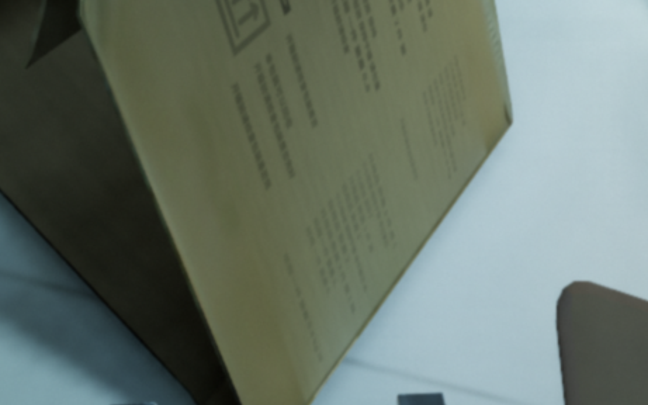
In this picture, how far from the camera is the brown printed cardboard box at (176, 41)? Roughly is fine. 37 centimetres.
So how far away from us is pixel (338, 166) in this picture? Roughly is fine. 46 centimetres.
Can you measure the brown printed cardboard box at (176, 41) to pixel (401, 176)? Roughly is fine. 16 centimetres.
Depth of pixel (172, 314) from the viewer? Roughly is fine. 43 centimetres.
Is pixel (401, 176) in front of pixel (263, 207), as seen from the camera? No.
